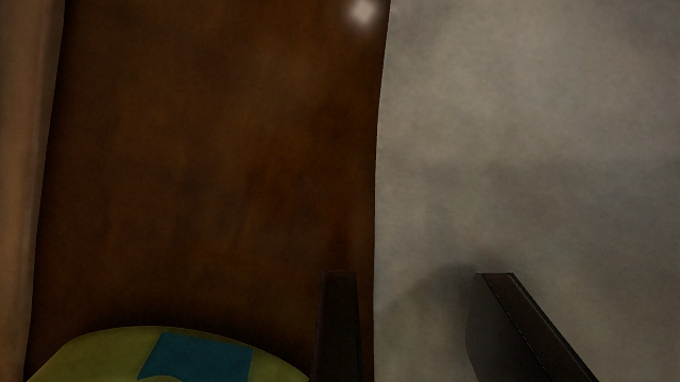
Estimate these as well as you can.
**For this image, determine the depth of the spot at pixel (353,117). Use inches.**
Roughly 3.0 in from the viewpoint.

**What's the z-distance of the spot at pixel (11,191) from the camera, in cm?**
About 7.7 cm.

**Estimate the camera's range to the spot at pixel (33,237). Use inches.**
About 3.3 in.

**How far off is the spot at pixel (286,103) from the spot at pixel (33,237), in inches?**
I'd say 2.7 in.

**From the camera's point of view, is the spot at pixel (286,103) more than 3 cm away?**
Yep

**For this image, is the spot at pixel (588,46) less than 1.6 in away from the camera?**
Nope

